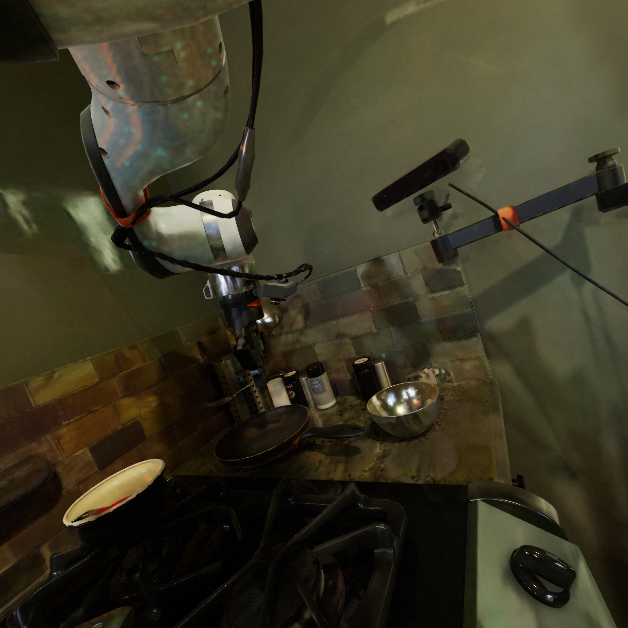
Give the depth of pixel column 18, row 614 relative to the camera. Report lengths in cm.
Approximately 35.5 centimeters.
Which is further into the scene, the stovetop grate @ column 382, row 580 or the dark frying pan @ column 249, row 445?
The dark frying pan.
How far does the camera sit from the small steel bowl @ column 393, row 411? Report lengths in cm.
Approximately 58.5 centimeters.
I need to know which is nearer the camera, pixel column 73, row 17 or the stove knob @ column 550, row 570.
Pixel column 73, row 17.
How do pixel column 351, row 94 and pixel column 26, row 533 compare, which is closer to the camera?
Pixel column 26, row 533.
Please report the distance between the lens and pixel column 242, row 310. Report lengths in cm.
Approximately 56.8 centimeters.
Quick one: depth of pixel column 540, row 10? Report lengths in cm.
Approximately 47.7 centimeters.
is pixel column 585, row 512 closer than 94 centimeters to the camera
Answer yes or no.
Yes.
